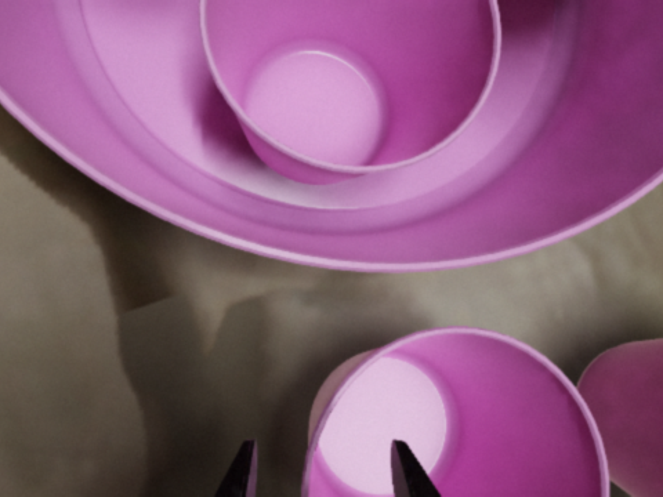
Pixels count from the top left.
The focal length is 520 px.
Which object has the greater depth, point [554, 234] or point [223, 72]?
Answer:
Point [223, 72].
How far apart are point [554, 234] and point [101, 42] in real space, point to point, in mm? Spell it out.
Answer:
One hundred sixty-nine millimetres.
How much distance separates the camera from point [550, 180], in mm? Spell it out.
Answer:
One hundred eighty-one millimetres.
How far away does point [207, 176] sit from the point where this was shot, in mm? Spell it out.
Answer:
One hundred ninety-six millimetres.
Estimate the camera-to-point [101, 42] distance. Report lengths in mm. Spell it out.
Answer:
One hundred ninety-two millimetres.
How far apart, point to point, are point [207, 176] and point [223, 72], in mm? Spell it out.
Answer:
Fifty millimetres.
